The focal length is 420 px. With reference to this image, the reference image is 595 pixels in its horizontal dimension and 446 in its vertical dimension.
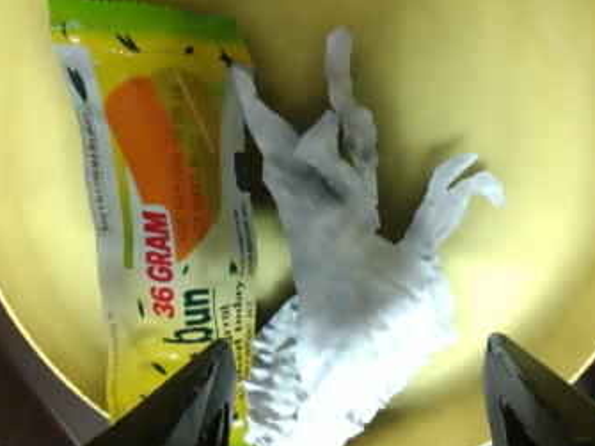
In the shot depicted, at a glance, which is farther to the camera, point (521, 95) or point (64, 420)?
point (64, 420)

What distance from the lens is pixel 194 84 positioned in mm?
120

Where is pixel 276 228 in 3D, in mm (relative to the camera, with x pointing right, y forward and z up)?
(-6, 134, -2)

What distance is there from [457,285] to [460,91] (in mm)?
59

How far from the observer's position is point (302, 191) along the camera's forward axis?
0.356ft

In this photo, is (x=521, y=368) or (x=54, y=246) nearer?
(x=521, y=368)

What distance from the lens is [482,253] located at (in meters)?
0.128

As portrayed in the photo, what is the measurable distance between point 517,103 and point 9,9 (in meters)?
0.136

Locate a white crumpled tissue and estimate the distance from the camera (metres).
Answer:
[306, 375], 0.111 metres

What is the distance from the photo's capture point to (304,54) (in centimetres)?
12.1

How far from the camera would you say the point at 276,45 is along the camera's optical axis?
12.2cm

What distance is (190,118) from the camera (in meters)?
0.122

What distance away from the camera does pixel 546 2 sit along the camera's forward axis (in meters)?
0.109

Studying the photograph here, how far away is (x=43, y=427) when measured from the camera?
0.527 ft

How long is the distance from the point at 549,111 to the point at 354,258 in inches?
2.79

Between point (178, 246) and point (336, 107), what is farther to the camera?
point (178, 246)

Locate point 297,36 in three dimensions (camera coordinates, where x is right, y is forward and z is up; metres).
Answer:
(0.001, 0.121, 0.052)

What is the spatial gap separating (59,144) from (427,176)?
111mm
